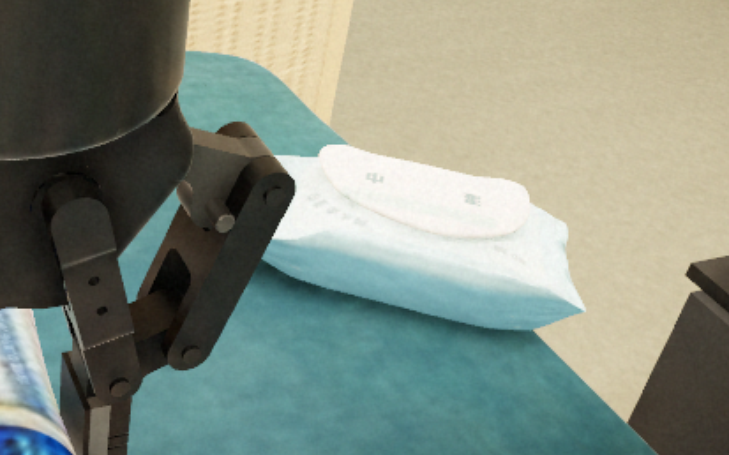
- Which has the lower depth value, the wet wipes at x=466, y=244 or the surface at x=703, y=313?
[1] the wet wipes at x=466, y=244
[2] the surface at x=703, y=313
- 1
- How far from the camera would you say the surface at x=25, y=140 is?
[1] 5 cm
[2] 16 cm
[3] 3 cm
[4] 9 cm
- 2
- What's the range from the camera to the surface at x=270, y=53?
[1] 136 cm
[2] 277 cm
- 1
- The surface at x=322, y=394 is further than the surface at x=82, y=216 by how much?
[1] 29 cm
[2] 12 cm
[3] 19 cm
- 1
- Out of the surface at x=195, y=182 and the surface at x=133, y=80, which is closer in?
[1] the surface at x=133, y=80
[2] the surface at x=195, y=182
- 1
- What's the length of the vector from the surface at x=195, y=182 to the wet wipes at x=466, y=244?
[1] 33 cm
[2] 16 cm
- 1
